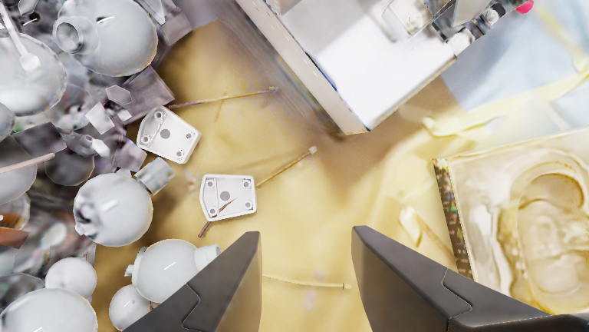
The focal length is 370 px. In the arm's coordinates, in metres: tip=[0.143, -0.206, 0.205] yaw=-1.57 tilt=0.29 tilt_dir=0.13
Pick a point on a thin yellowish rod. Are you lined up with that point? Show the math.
Thin yellowish rod: at (344, 286)
Where the gripper would land: (299, 198)
Gap right in the image ~ 0.024 m
Gap up in the image ~ -0.053 m
Image right, in the arm's axes = (cos(yaw), sin(yaw)) = (cos(-1.57), sin(-1.57)) = (0.001, -1.000)
Image up, in the arm's axes = (-sin(yaw), cos(yaw)) = (1.000, 0.001)
Move = gap right * image right + gap up * image up = 0.024 * (0.001, -1.000) + (-0.053) * (1.000, 0.001) = (-0.053, -0.024) m
New position = tip + move = (0.143, -0.206) + (-0.053, -0.024) = (0.090, -0.230) m
Length of the move = sqrt((-0.053)**2 + (-0.024)**2) = 0.058 m
Lined up (within 0.02 m)? 0.058 >= 0.02, so no
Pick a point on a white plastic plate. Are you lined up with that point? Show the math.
White plastic plate: at (159, 123)
Where the gripper would land: (299, 198)
Gap right in the image ~ -0.081 m
Gap up in the image ~ 0.049 m
Image right, in the arm's axes = (cos(yaw), sin(yaw)) = (cos(-1.57), sin(-1.57)) = (0.001, -1.000)
Image up, in the arm's axes = (-sin(yaw), cos(yaw)) = (1.000, 0.001)
Move = gap right * image right + gap up * image up = -0.081 * (0.001, -1.000) + 0.049 * (1.000, 0.001) = (0.049, 0.081) m
New position = tip + move = (0.143, -0.206) + (0.049, 0.081) = (0.192, -0.125) m
Length of the move = sqrt(0.049**2 + 0.081**2) = 0.095 m
Lined up (within 0.02 m)? 0.095 >= 0.02, so no
